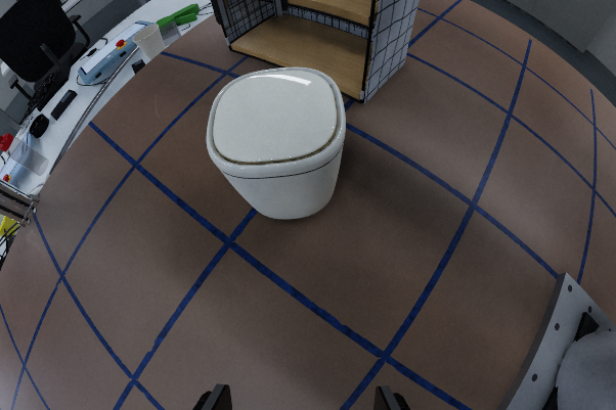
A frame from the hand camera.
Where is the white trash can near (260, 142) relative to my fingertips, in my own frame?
left by 4 cm, up by 17 cm and forward by 8 cm
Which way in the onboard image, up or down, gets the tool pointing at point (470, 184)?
up
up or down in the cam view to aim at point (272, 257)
up
